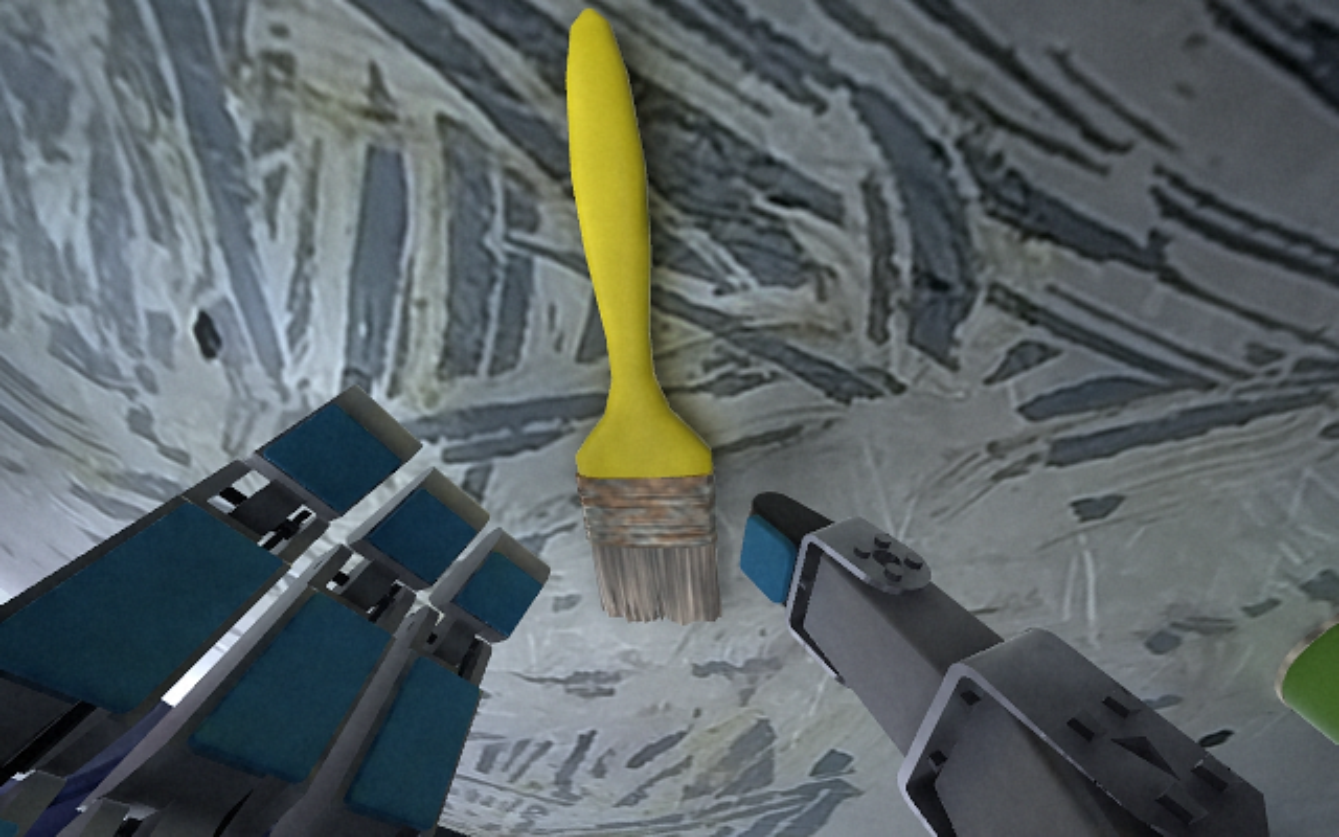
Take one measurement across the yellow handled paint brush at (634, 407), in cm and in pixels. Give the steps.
Actual size ≈ 19.8 cm
Endpoints: (575, 22), (666, 616)
Size in the image = sqrt((666 - 575)^2 + (616 - 22)^2) = 601 px
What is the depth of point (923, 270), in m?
0.122
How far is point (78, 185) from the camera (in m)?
0.140
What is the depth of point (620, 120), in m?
0.105
